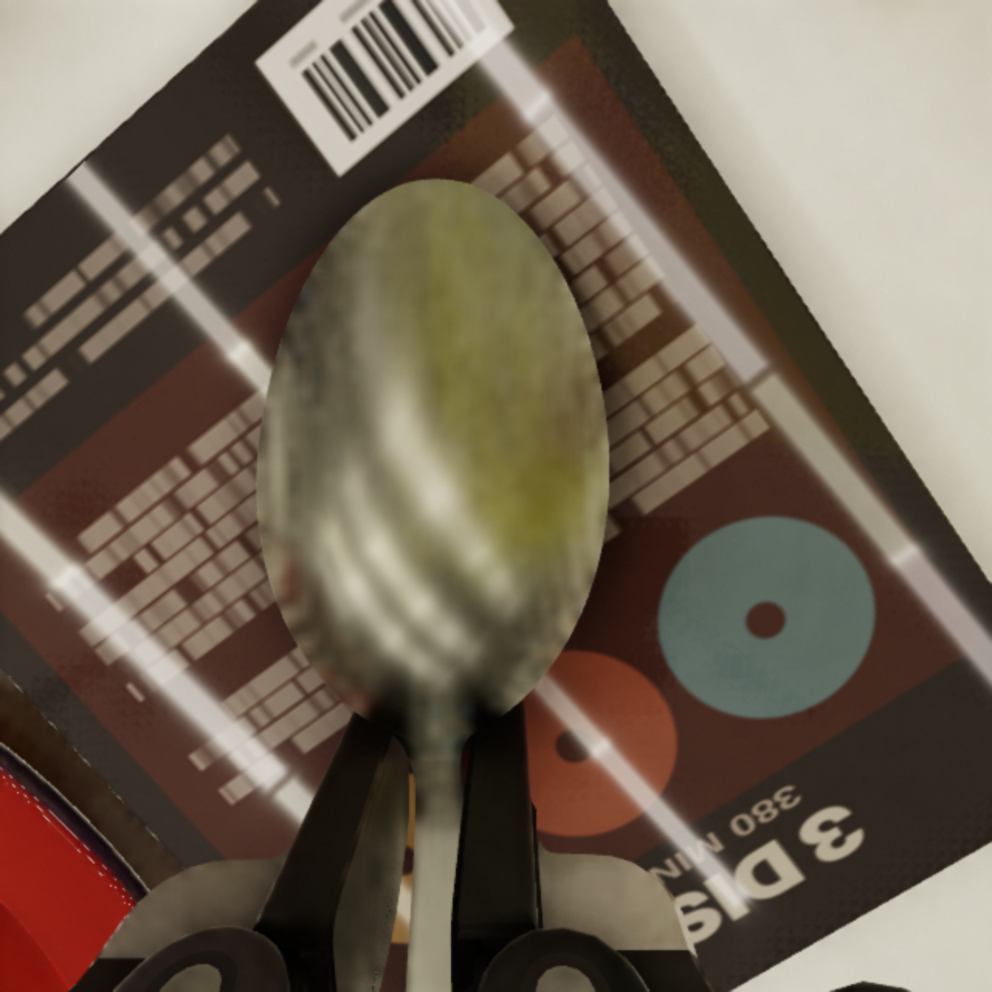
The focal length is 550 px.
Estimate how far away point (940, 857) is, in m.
0.09
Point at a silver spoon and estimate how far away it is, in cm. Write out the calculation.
Pixel: (420, 456)
Edge pixels: (271, 585), (591, 585)
Size in pixels = 591 - 271 = 320 px
Real size ≈ 3.7 cm
Distance from the camera = focal length · real size / size in pixels = 550 · 3.7 / 320 = 6.4 cm
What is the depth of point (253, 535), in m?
0.09
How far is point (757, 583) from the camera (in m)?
0.09
